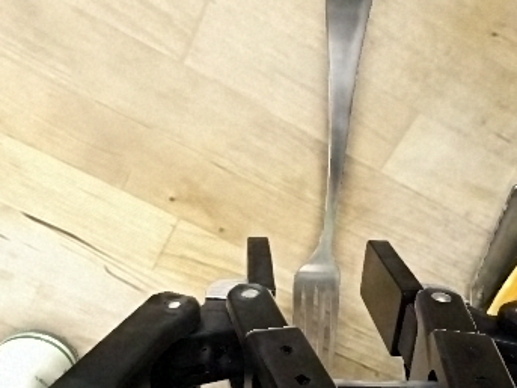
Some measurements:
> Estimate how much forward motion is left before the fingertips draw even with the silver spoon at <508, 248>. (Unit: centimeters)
7.8
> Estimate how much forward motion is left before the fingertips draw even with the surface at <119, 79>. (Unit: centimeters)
8.2
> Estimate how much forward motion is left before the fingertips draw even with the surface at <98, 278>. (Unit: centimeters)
8.2
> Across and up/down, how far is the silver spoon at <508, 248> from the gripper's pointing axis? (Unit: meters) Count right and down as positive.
0.115, 0.029
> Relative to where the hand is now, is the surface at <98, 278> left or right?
left
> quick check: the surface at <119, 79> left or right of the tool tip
left
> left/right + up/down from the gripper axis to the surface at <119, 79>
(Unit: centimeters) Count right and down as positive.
-7.9, -5.4
